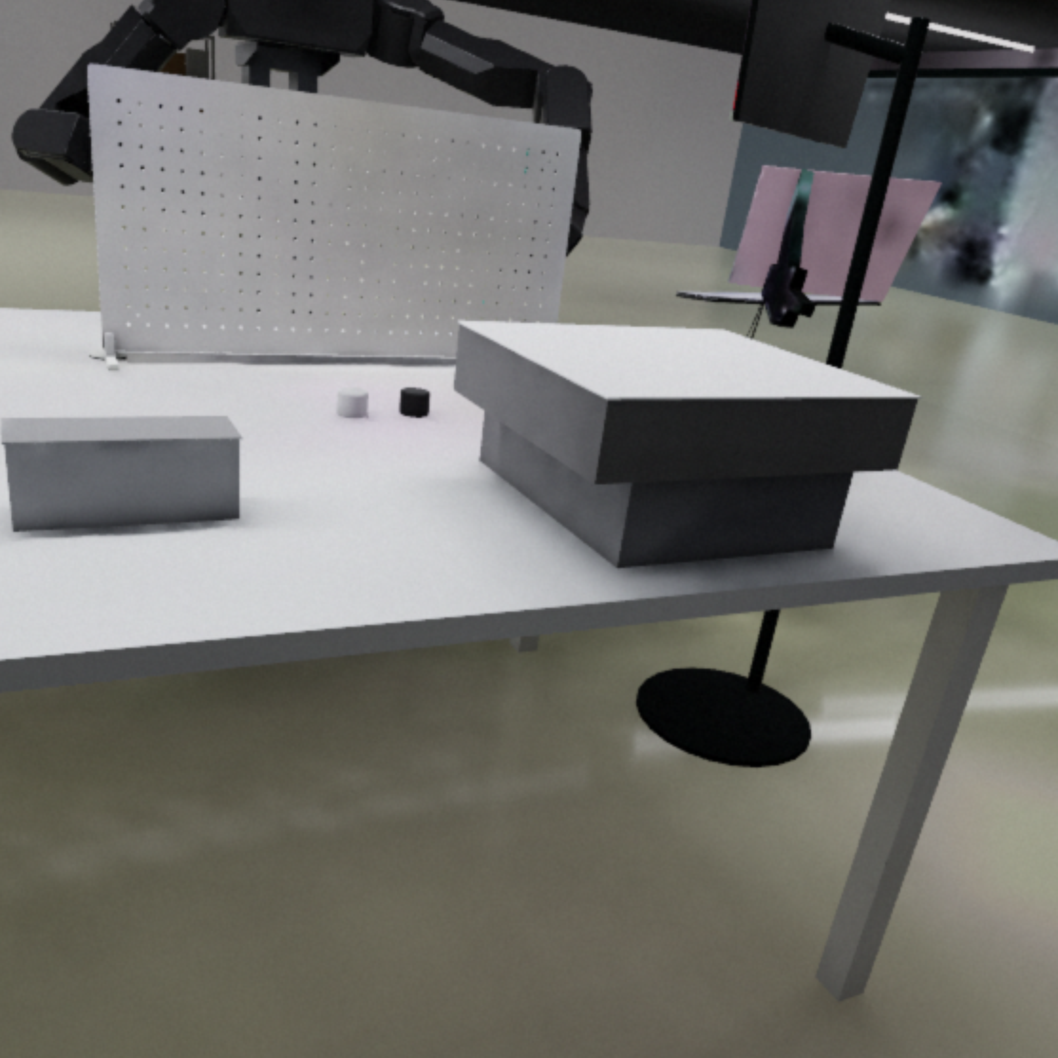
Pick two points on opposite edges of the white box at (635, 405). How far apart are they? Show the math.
True size ~ 43.3 cm
Edges: (467, 399), (913, 415)
Size in pixels = sqrt((913 - 467)**2 + (415 - 399)**2) = 446 px
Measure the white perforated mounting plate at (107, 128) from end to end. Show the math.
True size ~ 71.6 cm
Edges: (95, 217), (569, 217)
Size in pixels = 569 - 95 = 474 px
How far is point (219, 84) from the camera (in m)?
1.293
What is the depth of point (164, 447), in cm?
84.0
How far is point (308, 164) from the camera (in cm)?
138.0
